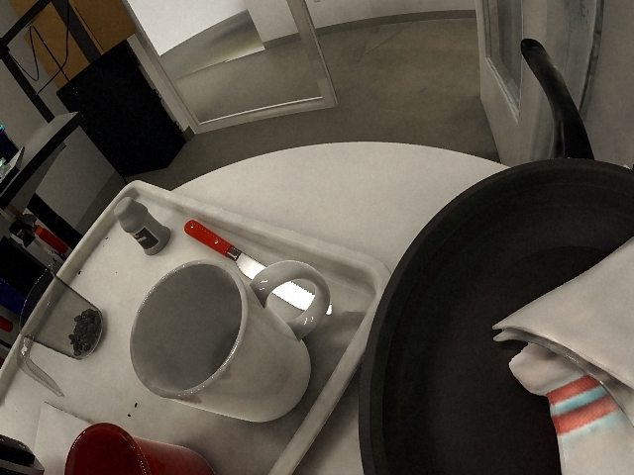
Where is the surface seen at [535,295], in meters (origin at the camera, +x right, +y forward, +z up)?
(0.160, 0.192, -0.042)

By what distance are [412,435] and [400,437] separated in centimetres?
1.1

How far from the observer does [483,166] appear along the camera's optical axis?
285 millimetres

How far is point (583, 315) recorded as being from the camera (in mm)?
132

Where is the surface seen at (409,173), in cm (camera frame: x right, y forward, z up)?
(9.4, 30.9, 6.5)

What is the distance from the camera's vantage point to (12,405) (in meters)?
0.270

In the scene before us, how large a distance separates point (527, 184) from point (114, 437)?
351 mm

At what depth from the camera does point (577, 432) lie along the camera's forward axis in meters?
0.084

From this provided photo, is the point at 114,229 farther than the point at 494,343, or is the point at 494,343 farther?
the point at 114,229

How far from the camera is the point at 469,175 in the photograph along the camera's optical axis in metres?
0.284

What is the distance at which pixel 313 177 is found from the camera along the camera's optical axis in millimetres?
349

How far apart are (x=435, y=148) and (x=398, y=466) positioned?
30.0cm

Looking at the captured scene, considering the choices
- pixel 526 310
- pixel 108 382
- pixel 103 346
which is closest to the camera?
pixel 526 310

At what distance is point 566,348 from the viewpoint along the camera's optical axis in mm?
120

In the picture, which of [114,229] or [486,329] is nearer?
[486,329]

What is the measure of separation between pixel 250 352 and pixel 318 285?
6.4cm

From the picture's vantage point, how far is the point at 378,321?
166 millimetres
